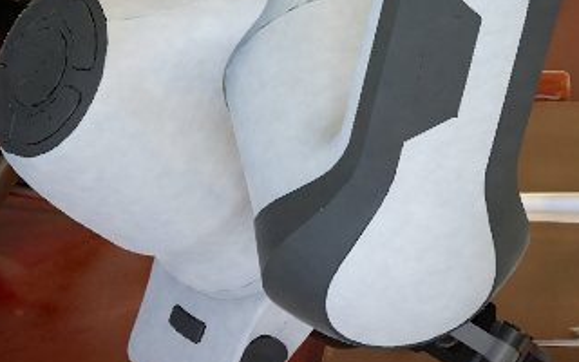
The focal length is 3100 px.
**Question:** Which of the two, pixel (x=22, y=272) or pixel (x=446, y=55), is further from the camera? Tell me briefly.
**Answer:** Looks like pixel (x=22, y=272).

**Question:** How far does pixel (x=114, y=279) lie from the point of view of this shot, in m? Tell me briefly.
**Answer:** Roughly 1.571m from the viewpoint.

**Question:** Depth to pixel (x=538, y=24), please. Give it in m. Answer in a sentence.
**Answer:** I'd estimate 1.047m.

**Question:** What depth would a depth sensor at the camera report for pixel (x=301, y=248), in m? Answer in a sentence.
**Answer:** Pixel (x=301, y=248) sits about 1.111m away.

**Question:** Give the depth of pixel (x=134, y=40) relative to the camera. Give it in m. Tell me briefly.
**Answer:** Depth: 1.158m.

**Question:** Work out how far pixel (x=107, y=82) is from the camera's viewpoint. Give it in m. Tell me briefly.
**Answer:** Depth: 1.152m.

